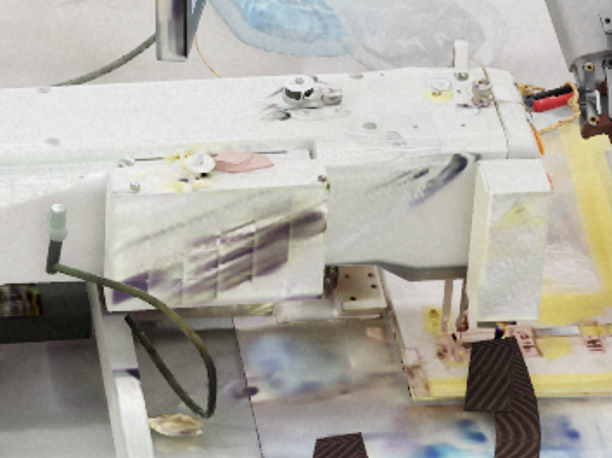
Operator: What's the distance to the spot at (308, 317) from the camera position in m? Just the number.
Robot: 3.34
Operator: Can you tell if the spot at (263, 151) is more than 2 meters away from the camera? Return a boolean.
Robot: True
Operator: How far away does the spot at (140, 251) sit from the point where this was shot in m? Just the number.
Robot: 3.08
Operator: If I'm looking through this camera, how far away is the spot at (536, 332) in m? Just the number.
Robot: 3.33
